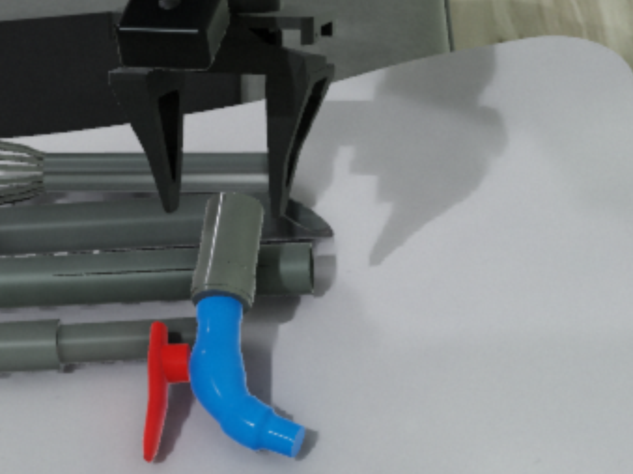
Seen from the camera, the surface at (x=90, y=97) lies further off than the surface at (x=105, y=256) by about 24cm.
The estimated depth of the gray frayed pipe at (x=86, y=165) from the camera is 116cm.
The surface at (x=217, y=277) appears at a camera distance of 105cm.
